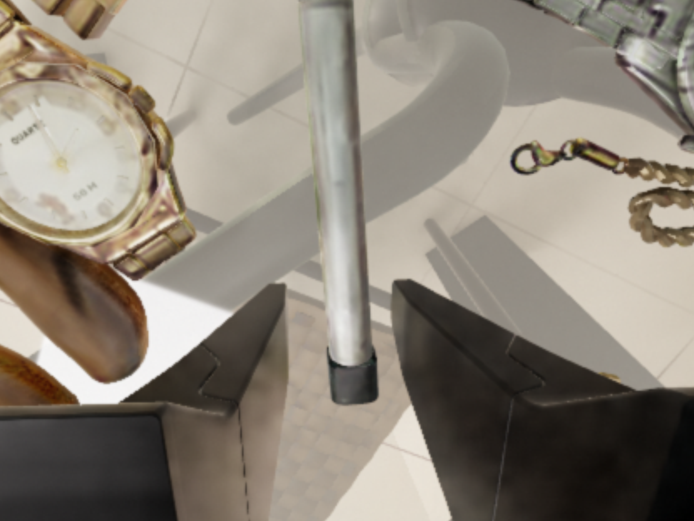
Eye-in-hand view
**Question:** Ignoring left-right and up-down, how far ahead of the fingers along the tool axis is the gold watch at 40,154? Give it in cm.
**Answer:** The approach-axis offset between the TCP and the gold watch at 40,154 is 1.3 centimetres.

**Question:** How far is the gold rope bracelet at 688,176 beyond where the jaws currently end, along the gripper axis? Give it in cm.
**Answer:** The gold rope bracelet at 688,176 lies ahead of the gripper tips, along the gripper axis, by 2.6 centimetres.

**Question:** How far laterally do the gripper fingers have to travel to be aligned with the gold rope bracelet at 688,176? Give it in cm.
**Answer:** The left/right displacement of the gold rope bracelet at 688,176 relative to the tool tip is 9.2 centimetres to the right.

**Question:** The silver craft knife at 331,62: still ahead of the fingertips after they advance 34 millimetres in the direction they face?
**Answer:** Nope

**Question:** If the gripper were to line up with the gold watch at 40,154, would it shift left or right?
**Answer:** In this image, the gold watch at 40,154 sits on the gripper's left.

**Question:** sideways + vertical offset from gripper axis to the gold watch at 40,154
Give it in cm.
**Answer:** Aligning the claw with the gold watch at 40,154 in the end effector's frame takes 6.8 centimetres to the left and 3.1 centimetres up.

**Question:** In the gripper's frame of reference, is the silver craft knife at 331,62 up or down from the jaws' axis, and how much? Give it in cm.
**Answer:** For the arm to point straight at the silver craft knife at 331,62, its up/down shift in the end effector's frame is 5.1 centimetres up.

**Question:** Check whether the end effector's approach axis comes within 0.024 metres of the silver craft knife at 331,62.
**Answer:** Nope

